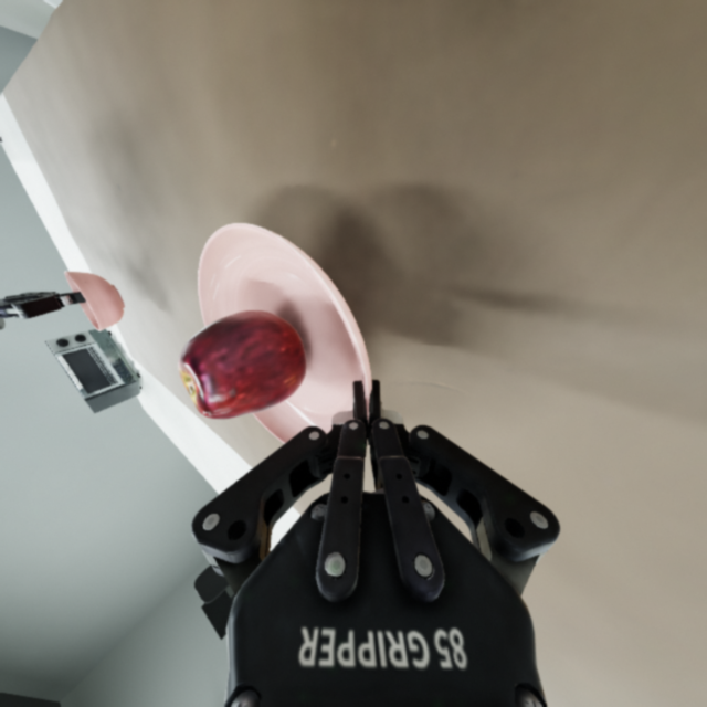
### How far above or below the gripper's pointing line does the dark red apple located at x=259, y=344 sit in the in-hand camera?
Looking through the wrist camera, the vertical separation between the gripper's forward line and the dark red apple is 3.2 centimetres up.

### Do I correct left or right to get aligned with the dark red apple?
With the gripper as reference, the dark red apple sits to the left.

### Looking down the gripper's axis, how far ahead of the tips is the dark red apple?
Ignoring sideways offset, the dark red apple is ahead of the fingertips along the gripper's axis by 0.7 centimetres.

